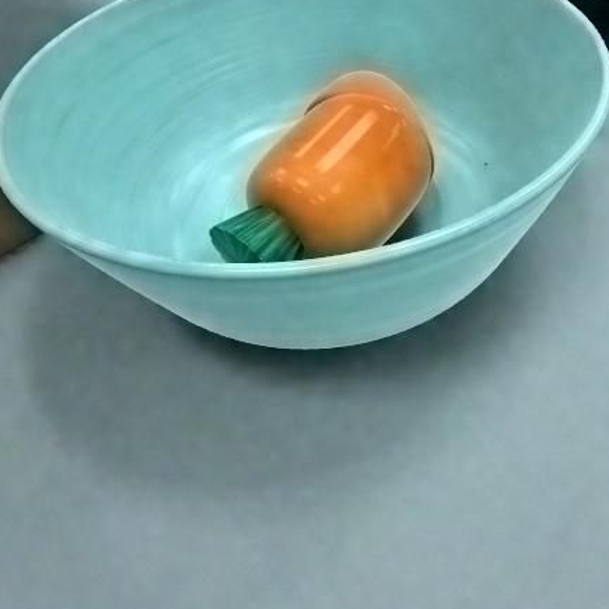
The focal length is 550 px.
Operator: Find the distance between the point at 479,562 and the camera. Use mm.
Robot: 99 mm
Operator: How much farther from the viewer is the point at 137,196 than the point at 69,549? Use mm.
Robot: 33 mm
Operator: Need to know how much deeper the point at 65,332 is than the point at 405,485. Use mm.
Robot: 37 mm
